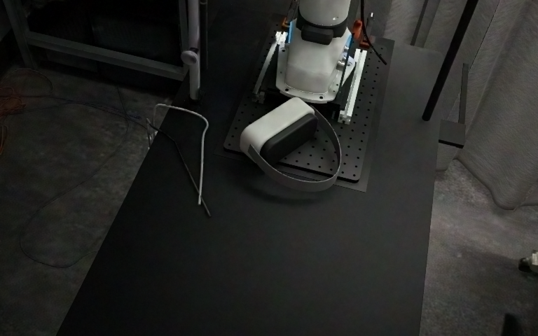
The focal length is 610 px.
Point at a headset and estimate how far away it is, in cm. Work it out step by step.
Position in the image: (266, 137)
Edges: (264, 115), (333, 184)
Apparent size = √((333 - 264)² + (184 - 115)²) = 98 px
Physical size ≈ 20.4 cm
Distance = focal length · physical size / apparent size = 610 · 20.4 / 98 = 127.0 cm
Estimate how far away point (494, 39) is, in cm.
204.8
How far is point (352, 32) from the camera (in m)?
1.322
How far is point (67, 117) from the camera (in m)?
2.744
